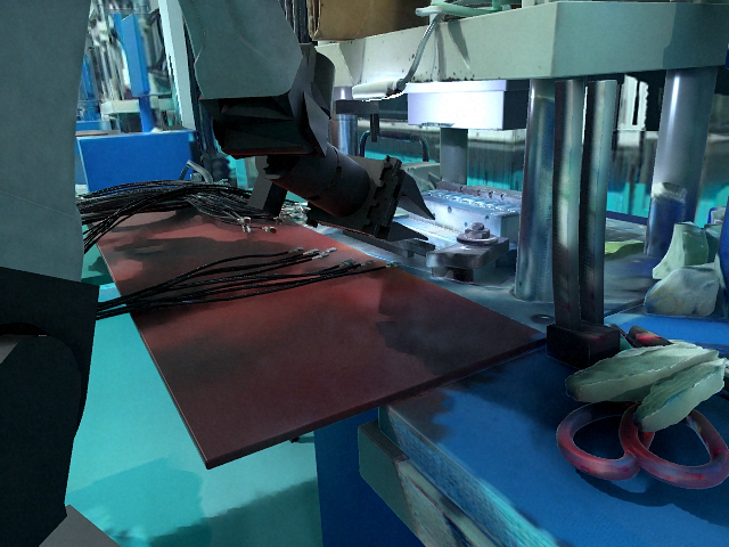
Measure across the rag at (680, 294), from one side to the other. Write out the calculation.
Physical size ≈ 4.0 cm
Edge pixels: (680, 314), (682, 266)
Size in pixels = √((682 - 680)² + (314 - 266)²) = 48 px
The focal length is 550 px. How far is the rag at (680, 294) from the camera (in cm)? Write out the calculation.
Depth = focal length · physical size / size in pixels = 550 · 4.0 / 48 = 45.8 cm
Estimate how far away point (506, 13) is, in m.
0.419
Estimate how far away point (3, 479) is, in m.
0.140
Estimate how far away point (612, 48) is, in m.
0.414
